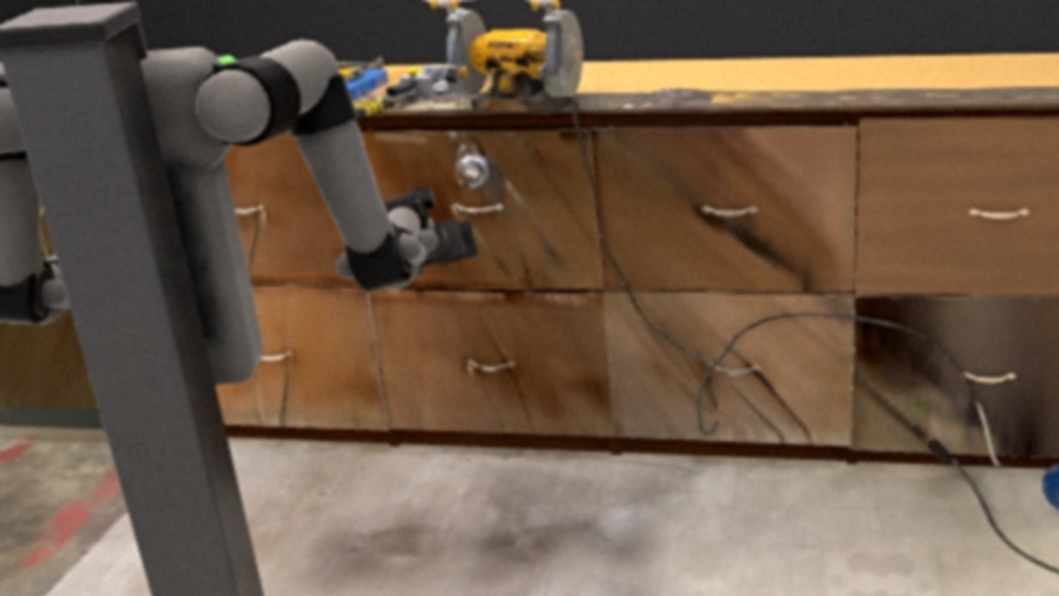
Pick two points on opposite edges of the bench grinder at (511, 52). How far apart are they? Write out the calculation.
True span ≈ 27.1 cm
Opposite edges: (447, 52), (583, 52)
Span in the image = 583 − 447 = 136 px
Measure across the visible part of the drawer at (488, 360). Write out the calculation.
True span ≈ 53.1 cm
Opposite edges: (379, 359), (607, 363)
Span in the image = √((607 − 379)² + (363 − 359)²) = 228 px
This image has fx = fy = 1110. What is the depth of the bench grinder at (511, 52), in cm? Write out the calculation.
Distance = focal length × true span / span in the image = 1110 × 27.1 / 136 = 221.2 cm
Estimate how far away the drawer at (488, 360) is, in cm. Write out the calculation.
Distance = focal length × true span / span in the image = 1110 × 53.1 / 228 = 258.5 cm
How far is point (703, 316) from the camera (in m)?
2.376
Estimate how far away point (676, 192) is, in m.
2.279
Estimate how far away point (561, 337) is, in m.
2.449
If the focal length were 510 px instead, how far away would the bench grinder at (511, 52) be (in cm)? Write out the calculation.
Distance = focal length × true span / span in the image = 510 × 27.1 / 136 = 101.6 cm
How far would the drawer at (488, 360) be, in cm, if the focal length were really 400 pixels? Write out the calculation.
Distance = focal length × true span / span in the image = 400 × 53.1 / 228 = 93.2 cm
